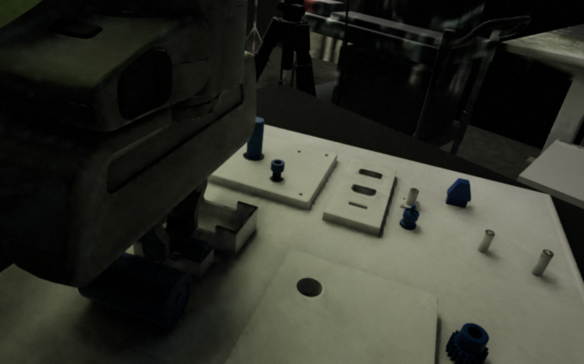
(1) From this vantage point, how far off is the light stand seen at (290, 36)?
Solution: about 69.0cm
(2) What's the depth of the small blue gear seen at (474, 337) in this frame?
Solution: about 24.8cm
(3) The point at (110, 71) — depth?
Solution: about 14.6cm
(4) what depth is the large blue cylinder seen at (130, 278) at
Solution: about 23.3cm
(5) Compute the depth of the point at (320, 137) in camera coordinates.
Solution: about 52.8cm
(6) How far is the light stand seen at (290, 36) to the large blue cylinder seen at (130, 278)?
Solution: about 55.1cm
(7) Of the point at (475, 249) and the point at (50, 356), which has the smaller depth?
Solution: the point at (50, 356)
